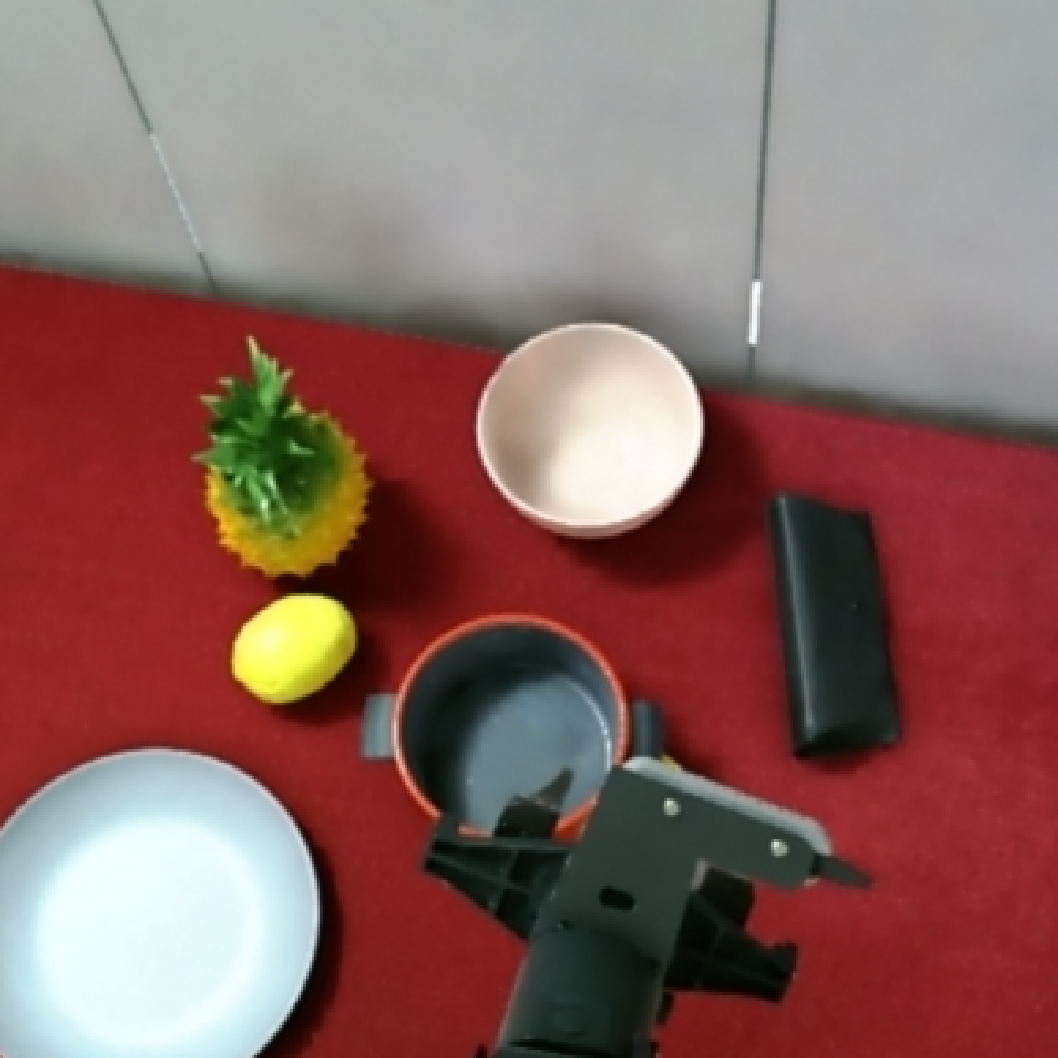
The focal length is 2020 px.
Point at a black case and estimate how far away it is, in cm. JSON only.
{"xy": [826, 665], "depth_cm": 128.7}
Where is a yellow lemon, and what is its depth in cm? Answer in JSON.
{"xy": [302, 649], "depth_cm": 127.3}
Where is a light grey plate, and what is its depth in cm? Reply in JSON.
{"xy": [86, 925], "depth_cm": 125.5}
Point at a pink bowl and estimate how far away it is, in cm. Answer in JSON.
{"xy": [583, 422], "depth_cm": 139.5}
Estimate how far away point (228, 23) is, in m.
1.180
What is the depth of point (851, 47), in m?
1.083
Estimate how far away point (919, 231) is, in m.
1.230
